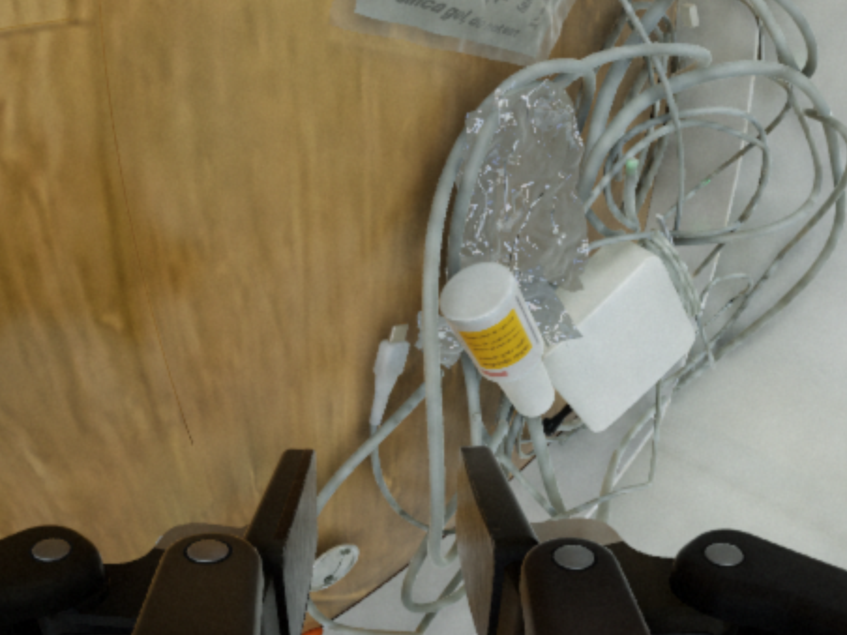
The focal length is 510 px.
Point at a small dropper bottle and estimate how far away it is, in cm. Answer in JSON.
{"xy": [506, 319], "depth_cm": 15.1}
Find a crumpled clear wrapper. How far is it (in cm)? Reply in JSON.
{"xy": [546, 205], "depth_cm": 16.6}
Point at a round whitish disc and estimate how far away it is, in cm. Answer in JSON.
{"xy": [326, 572], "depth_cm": 18.7}
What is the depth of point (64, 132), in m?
0.081
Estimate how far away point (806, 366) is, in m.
0.263
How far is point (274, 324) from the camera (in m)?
0.133
